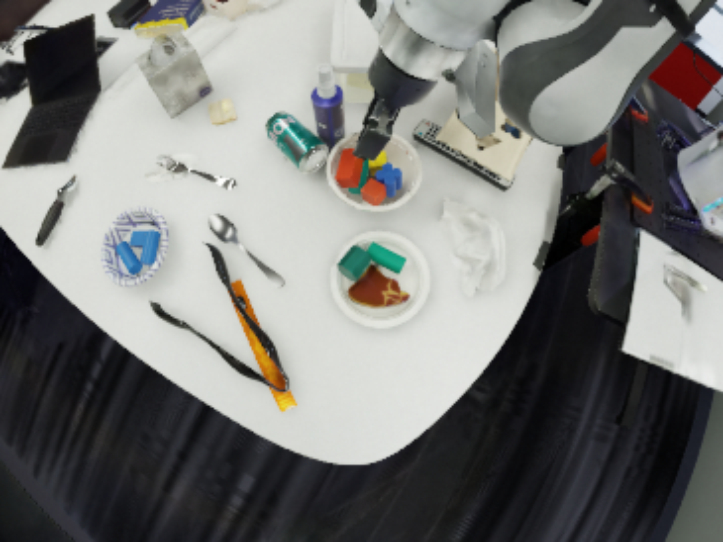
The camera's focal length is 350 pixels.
> For this image, determine the depth of the black handled utensil at pixel (46, 228).
[A] 549 mm [B] 1135 mm [C] 265 mm
[A] 549 mm
> Depth to the red block at pixel (347, 175), please.
[A] 317 mm [B] 536 mm [C] 188 mm
[B] 536 mm
> The surface at (484, 6) or the laptop at pixel (48, 123), which one's closer?
[A] the laptop at pixel (48, 123) [B] the surface at (484, 6)
[B] the surface at (484, 6)
> In this picture, how far from the camera is the white bowl at pixel (411, 179)?
[A] 561 mm [B] 339 mm
[A] 561 mm
> how far away is the brown toy meat slice at pixel (365, 289) from the camera in this shot
[A] 533 mm [B] 787 mm
[A] 533 mm
> What's the camera's distance to the surface at (587, 325)?
[A] 1272 mm [B] 1894 mm
[A] 1272 mm
> Give me the range from the camera to the surface at (660, 236).
[A] 408 mm [B] 100 mm [C] 825 mm [D] 202 mm
[A] 408 mm
> The surface at (351, 190): less than 1100 mm from camera?
[A] Yes [B] No
[A] Yes
